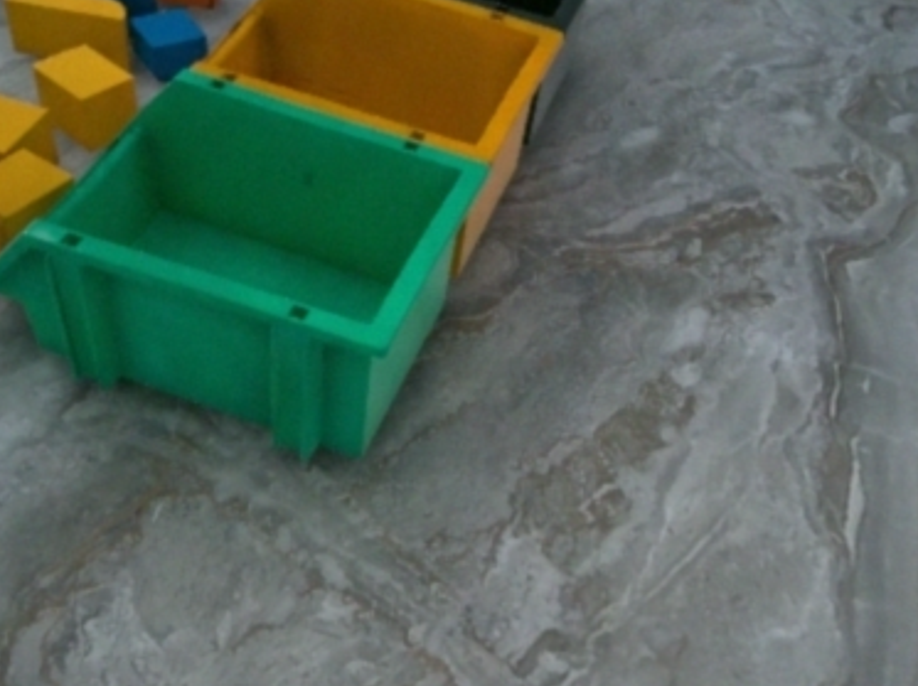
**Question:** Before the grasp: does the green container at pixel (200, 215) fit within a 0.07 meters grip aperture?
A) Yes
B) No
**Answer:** B

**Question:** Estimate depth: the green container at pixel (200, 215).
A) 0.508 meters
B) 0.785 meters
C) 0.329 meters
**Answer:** A

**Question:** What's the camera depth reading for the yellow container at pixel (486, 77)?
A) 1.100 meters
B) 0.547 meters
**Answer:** B

